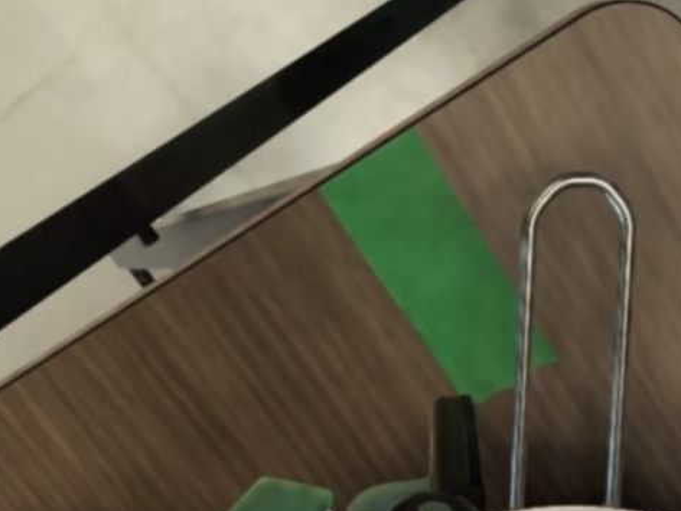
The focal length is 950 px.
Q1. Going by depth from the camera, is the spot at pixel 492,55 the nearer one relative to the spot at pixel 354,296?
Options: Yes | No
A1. No

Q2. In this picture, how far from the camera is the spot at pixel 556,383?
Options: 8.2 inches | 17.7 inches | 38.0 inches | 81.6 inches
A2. 8.2 inches

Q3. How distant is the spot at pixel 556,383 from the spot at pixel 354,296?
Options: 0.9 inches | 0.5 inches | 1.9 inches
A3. 1.9 inches

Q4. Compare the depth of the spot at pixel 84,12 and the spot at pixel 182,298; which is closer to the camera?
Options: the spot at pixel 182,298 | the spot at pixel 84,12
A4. the spot at pixel 182,298

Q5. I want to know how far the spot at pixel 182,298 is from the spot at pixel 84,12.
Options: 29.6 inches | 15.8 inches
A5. 29.6 inches

